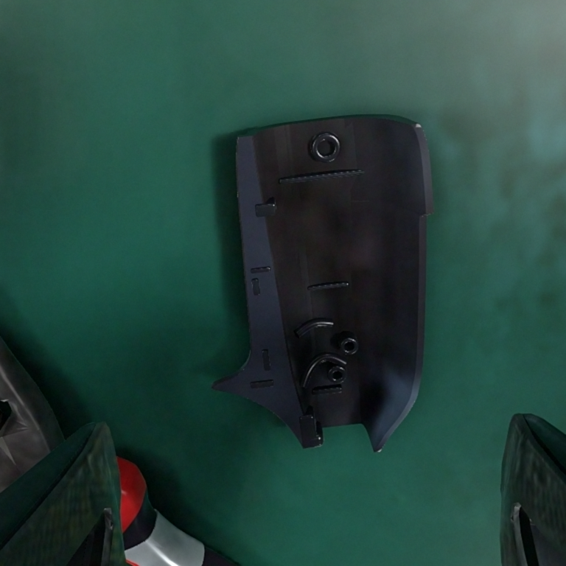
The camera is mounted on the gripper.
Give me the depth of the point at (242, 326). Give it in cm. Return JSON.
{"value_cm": 15.0}
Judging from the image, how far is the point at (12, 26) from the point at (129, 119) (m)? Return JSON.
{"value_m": 0.026}
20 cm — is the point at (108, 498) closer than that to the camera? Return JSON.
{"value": true}
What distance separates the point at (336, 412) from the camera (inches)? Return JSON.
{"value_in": 6.1}
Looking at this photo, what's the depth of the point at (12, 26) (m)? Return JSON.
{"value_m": 0.124}
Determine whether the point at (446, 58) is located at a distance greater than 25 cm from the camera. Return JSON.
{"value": false}
